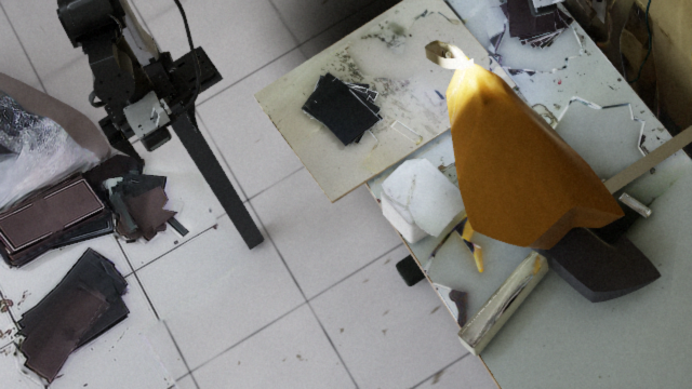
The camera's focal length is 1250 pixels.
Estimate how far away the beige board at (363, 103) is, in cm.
223.7
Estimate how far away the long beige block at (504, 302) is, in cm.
201.7
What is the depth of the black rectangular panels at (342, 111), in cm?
226.7
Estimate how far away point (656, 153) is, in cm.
209.2
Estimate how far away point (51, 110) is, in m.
3.06
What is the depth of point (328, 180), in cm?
215.5
